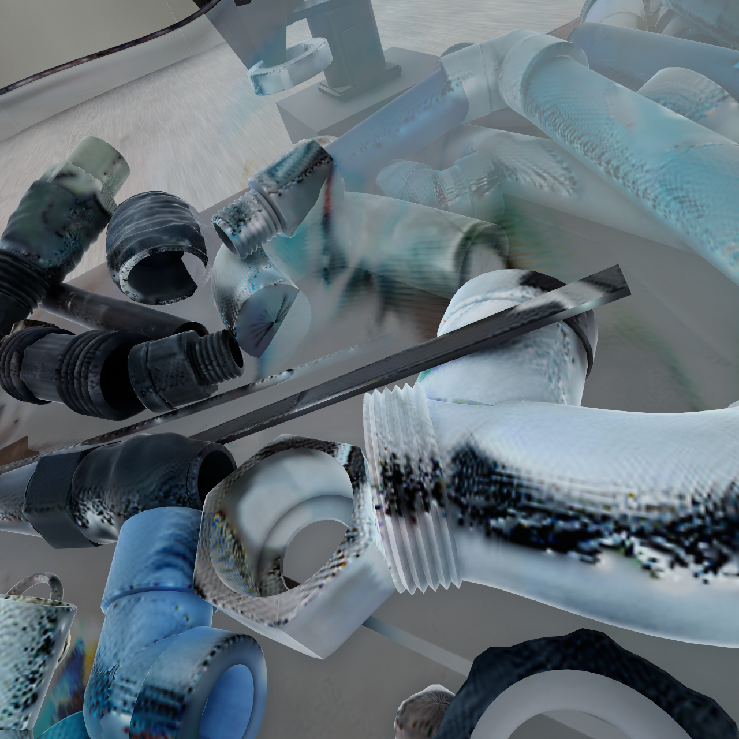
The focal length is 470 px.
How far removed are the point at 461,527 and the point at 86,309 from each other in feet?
0.764

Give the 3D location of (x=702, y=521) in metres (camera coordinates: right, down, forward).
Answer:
(0.052, 0.024, 0.074)

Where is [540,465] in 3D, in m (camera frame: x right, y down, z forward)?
(0.031, 0.017, 0.086)

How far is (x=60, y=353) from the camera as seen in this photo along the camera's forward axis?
0.189m

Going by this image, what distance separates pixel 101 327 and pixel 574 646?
0.242m

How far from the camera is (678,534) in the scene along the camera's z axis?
0.074 m

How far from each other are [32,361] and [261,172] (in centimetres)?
12.7

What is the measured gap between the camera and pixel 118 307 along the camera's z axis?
232mm

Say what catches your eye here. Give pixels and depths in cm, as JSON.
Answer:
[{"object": "dark-rimmed ring fitting", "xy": [644, 699], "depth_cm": 6.6}, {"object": "thin dark metal rod", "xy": [505, 322], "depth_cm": 10.9}, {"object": "threaded pipe fitting", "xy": [278, 188], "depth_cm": 18.2}, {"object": "small black adapter", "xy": [194, 366], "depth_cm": 18.1}, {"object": "black pipe fitting", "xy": [142, 238], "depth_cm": 23.5}, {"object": "white hexagonal nut", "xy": [349, 587], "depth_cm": 10.6}]

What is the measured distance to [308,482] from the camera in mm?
140

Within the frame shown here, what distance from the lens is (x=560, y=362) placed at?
0.370ft

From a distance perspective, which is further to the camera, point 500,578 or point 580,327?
point 580,327

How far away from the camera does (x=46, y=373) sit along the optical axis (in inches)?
7.75

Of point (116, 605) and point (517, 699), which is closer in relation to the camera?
point (517, 699)

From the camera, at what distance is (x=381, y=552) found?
10.9cm

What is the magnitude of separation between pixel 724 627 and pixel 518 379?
2.14 inches

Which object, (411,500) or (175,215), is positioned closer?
(411,500)

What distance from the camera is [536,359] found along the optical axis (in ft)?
0.361
